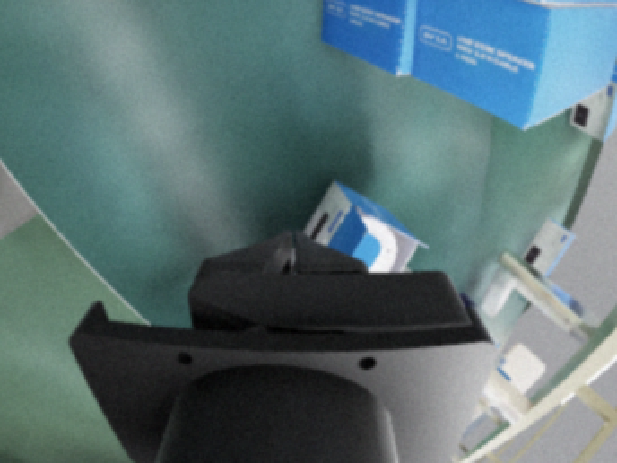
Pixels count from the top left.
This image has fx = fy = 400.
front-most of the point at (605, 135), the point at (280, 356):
The point at (280, 356).
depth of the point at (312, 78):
37.7 centimetres.
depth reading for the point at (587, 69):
24.0 centimetres.
